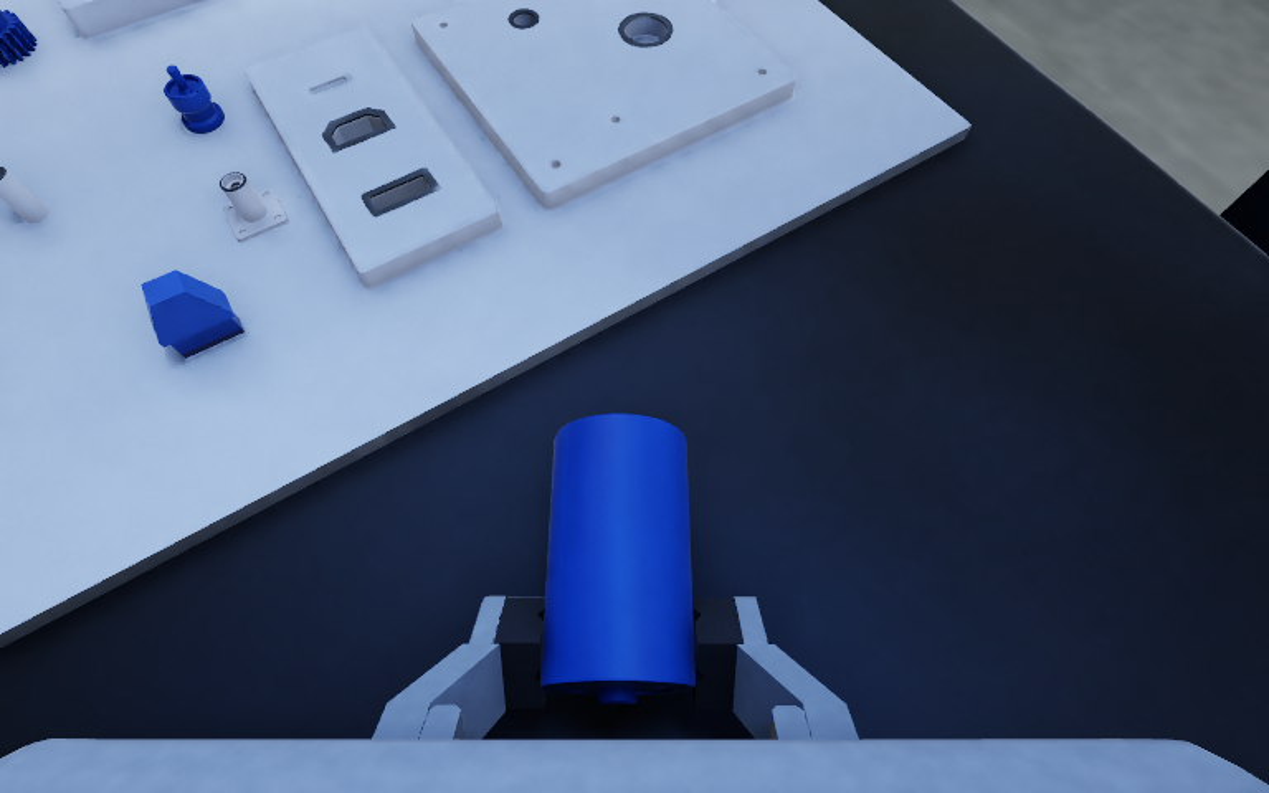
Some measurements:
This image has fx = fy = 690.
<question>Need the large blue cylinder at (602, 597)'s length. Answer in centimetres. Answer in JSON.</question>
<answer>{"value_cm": 6.2}</answer>
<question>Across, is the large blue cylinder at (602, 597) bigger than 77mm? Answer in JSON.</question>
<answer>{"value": false}</answer>
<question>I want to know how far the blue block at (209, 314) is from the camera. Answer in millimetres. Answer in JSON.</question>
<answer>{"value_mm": 203}</answer>
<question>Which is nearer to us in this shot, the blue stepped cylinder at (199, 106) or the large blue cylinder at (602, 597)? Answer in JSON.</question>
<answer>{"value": "large blue cylinder"}</answer>
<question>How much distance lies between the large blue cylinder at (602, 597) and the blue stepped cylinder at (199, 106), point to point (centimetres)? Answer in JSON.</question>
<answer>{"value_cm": 23.7}</answer>
